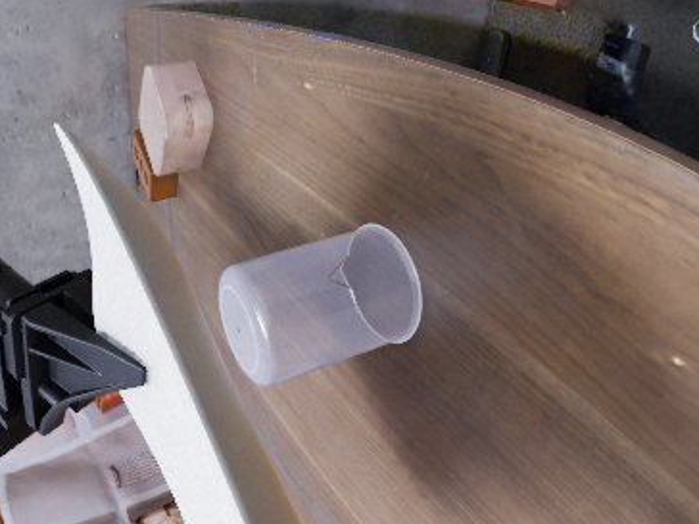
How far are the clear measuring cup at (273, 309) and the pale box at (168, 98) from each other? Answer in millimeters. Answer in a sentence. The actual distance between the clear measuring cup at (273, 309) and the pale box at (168, 98) is close to 330 mm.
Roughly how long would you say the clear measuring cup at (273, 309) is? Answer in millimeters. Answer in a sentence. The longest measurement of the clear measuring cup at (273, 309) is around 112 mm.
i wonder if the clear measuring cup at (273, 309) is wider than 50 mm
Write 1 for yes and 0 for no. 1
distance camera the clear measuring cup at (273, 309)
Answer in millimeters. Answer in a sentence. From the lens, the clear measuring cup at (273, 309) is about 246 mm away.
